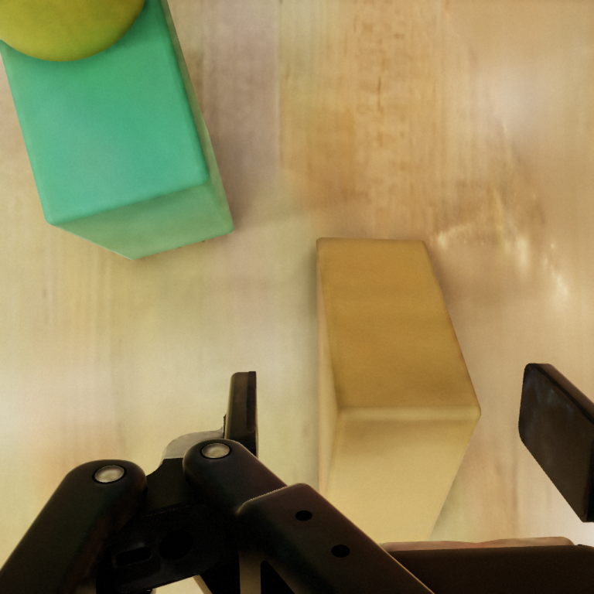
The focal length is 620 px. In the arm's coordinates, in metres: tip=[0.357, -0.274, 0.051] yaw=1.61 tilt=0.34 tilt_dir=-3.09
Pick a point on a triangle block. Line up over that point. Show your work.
Triangle block: at (376, 303)
Spot straight below the gripper: (364, 376)
Offset right in the image ≈ 0.001 m
Offset up in the image ≈ 0.023 m
Image right, in the arm's axes = (cos(yaw), sin(yaw)) = (cos(1.61), sin(1.61)) = (-0.039, 0.999)
Image up, in the arm's axes = (-sin(yaw), cos(yaw)) = (-0.999, -0.039)
Move = offset right × image right + offset up × image up = 0.001 × (-0.039, 0.999) + 0.023 × (-0.999, -0.039) = (-0.023, 0.000) m
Target = tip + move = (0.357, -0.274) + (-0.023, 0.000) = (0.334, -0.274) m
Length of the move = √((-0.023)² + 0.000²) = 0.023 m
Already lined up (within 0.02 m)? 0.023 ≥ 0.02, so no
